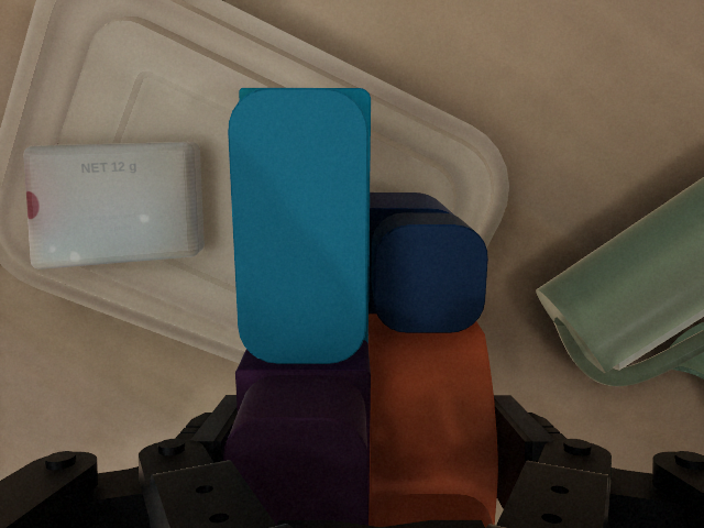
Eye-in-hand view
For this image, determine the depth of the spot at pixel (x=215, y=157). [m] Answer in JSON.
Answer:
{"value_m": 0.199}
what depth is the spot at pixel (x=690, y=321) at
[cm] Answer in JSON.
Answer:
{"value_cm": 22.8}
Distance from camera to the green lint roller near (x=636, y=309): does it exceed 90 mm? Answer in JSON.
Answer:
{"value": true}
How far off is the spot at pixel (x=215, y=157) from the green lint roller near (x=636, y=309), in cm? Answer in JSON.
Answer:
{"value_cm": 17.4}
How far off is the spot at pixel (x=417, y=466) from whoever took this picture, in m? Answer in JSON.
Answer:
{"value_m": 0.134}
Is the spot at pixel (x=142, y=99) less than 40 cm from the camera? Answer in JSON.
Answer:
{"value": true}
